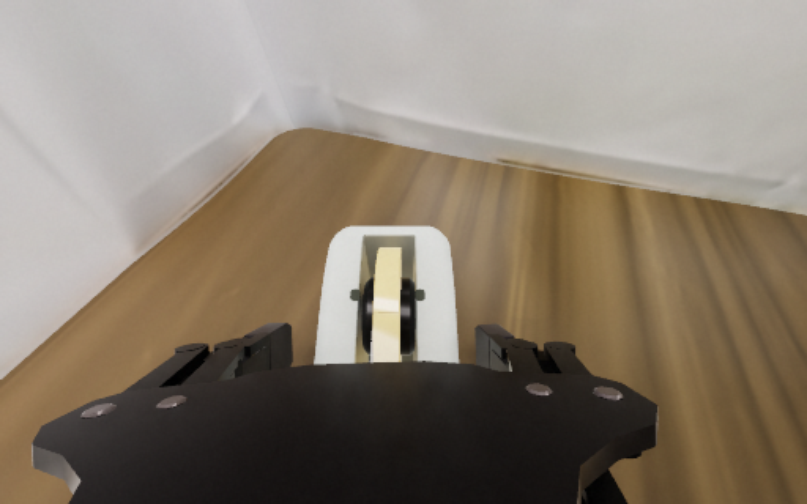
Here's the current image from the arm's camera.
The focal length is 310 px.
Give the lateral move that would center the gripper on point [275, 318]. Measure in centimeters.

Left: 6 cm.

If I'm looking through this camera, how far away is point [275, 318]? Measure in centimeters.

16 cm.

find the forward offset of point [733, 298] from the fingertips along the gripper's axis
Measure in centimeters.

5 cm.

Does point [303, 345] lie on the left-hand or right-hand side of the gripper?

Left.

Project the fingertip-to-point [303, 345] vector onto the approach axis: how long is it? Measure in centimeters.

4 cm.

Relative to the gripper, how far over to the left or right is point [733, 298]? Measure in centimeters.

Right: 19 cm.

